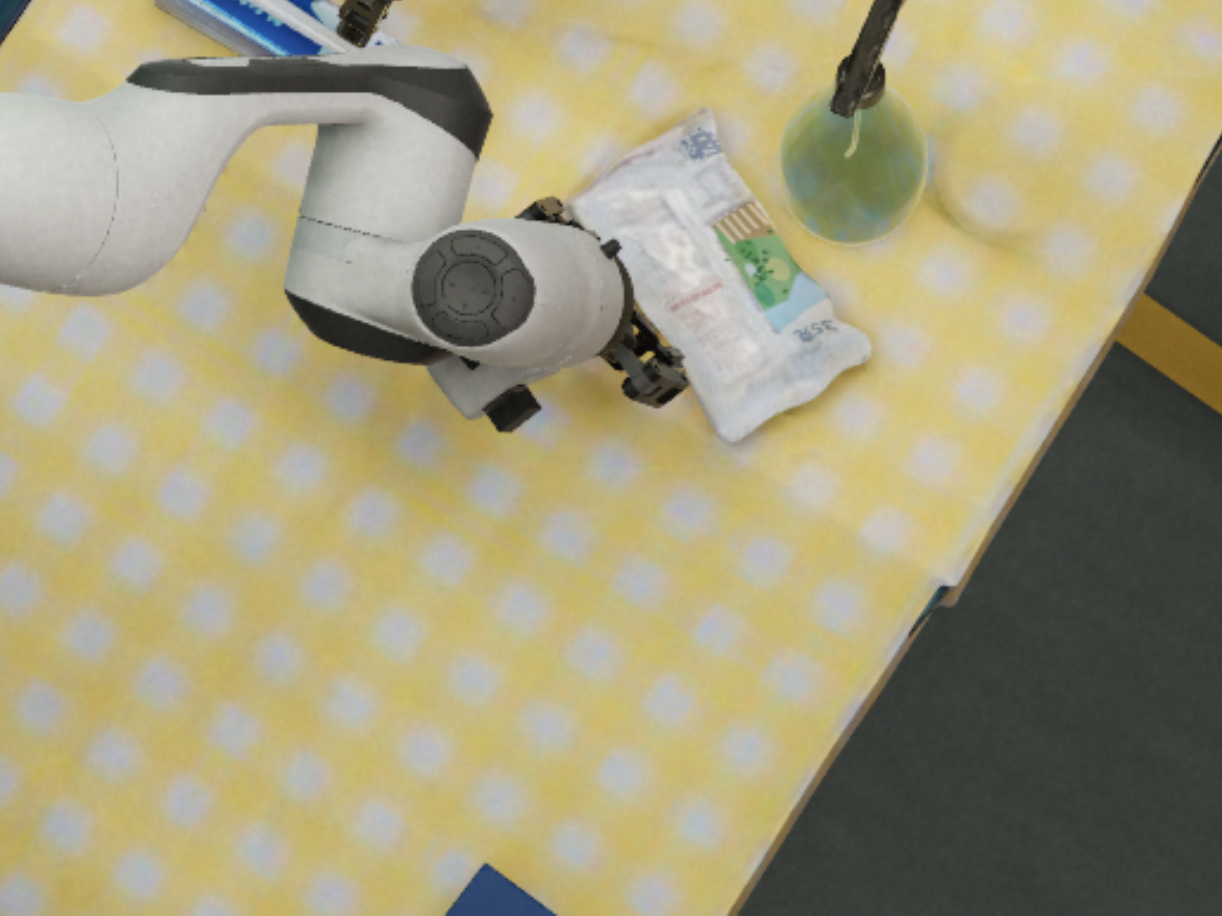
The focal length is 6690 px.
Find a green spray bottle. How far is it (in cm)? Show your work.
Position in the image: (853, 183)
Opposite edges: (778, 162), (927, 162)
Apparent size = 927 - 778 = 149 px
Physical size: about 9.5 cm
Distance = focal length * physical size / apparent size = 6690 * 9.5 / 149 = 426.5 cm
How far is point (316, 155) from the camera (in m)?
3.978
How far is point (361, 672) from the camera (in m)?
4.275
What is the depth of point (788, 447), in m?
4.302
